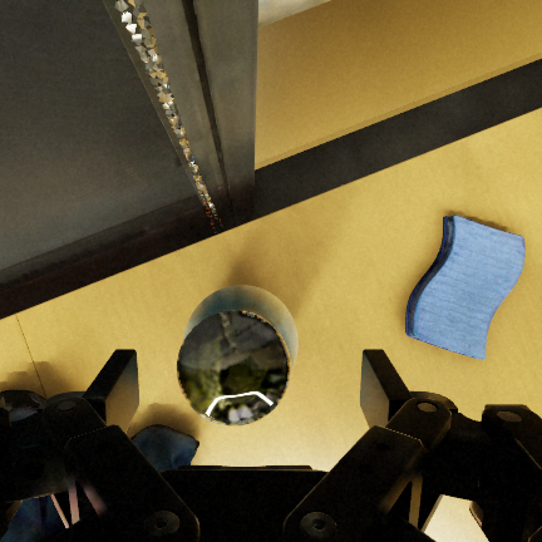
What does the blue sponge measure lengthwise?
(A) 2.6 cm
(B) 22.7 cm
(C) 5.3 cm
(D) 11.0 cm
Answer:
D
What's the camera's distance to the blue sponge?
(A) 41.4 cm
(B) 61.6 cm
Answer:
A
